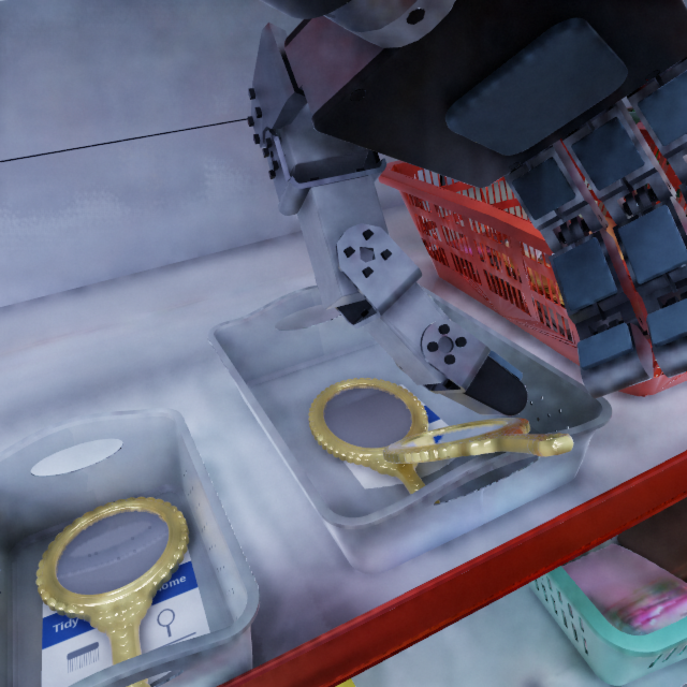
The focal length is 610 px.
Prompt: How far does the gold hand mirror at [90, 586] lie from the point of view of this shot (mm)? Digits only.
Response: 338

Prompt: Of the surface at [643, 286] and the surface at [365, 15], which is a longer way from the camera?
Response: surface at [643, 286]

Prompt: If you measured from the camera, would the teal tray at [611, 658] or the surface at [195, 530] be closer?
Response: surface at [195, 530]

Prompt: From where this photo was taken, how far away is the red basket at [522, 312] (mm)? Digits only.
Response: 536

